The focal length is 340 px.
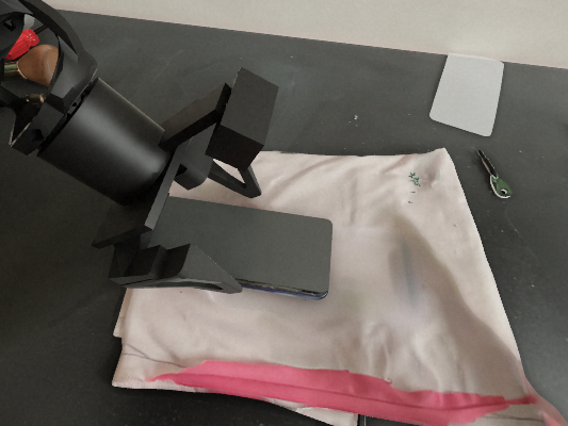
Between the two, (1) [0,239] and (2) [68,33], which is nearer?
(2) [68,33]

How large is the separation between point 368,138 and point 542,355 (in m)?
0.251

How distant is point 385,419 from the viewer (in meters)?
0.238

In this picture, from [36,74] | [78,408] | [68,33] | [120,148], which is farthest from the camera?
[36,74]

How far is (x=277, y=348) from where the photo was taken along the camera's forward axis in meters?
0.257

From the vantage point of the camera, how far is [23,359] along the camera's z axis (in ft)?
0.798

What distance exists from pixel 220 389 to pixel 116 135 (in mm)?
178

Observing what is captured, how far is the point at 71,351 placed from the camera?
24.9cm

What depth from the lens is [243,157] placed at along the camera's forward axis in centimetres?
16.4

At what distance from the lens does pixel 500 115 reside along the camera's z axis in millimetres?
428

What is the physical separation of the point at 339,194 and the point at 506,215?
16.8cm

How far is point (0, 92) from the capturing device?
0.197 meters

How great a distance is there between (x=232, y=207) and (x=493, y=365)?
243 mm

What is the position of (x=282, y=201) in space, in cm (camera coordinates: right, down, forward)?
(-0.1, -1.1, 32.8)

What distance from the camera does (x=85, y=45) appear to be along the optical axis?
1.462ft

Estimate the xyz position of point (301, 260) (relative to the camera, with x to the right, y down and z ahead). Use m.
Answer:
(0.014, 0.040, 0.285)

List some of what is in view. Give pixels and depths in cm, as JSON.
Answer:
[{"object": "light grey rectangular sheet", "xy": [468, 84], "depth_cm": 45.0}]

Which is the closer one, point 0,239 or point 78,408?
point 78,408
